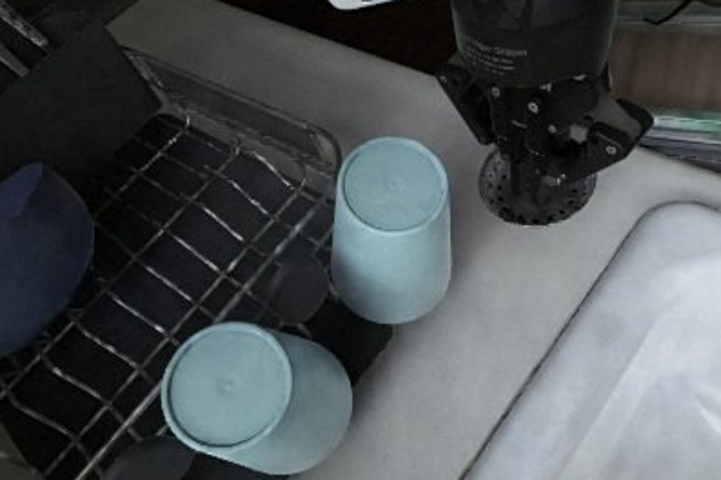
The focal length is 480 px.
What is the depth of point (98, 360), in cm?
40.1
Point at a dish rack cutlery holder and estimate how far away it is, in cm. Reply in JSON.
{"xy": [53, 104], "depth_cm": 42.3}
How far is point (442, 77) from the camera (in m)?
0.30
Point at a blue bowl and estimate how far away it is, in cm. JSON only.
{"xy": [0, 315], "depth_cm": 30.8}
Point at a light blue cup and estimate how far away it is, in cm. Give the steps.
Location: (400, 188)
Edges: (334, 230), (450, 230)
Apparent size = 450 − 334 = 116 px
Physical size ≈ 6.3 cm
Depth = focal length × physical size ÷ apparent size = 480 × 6.3 ÷ 116 = 26.1 cm
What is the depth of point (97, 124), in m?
0.46
